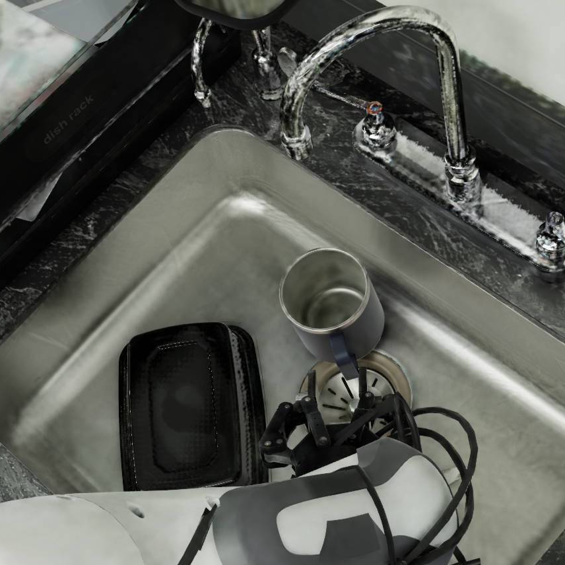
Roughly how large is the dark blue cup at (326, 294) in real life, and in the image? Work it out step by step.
Actual span ≈ 12.6 cm
Endpoints: (301, 254), (365, 355)
Apparent span = √((365 − 301)² + (355 − 254)²) = 120 px
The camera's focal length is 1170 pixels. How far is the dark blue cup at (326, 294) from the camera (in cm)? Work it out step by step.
Distance from the camera = focal length × actual span ÷ apparent span = 1170 × 12.6 ÷ 120 = 122.8 cm
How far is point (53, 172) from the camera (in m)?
1.118
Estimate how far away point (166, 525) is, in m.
0.597
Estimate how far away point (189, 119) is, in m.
1.203
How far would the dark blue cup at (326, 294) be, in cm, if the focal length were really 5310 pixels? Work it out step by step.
Distance from the camera = focal length × actual span ÷ apparent span = 5310 × 12.6 ÷ 120 = 557.5 cm
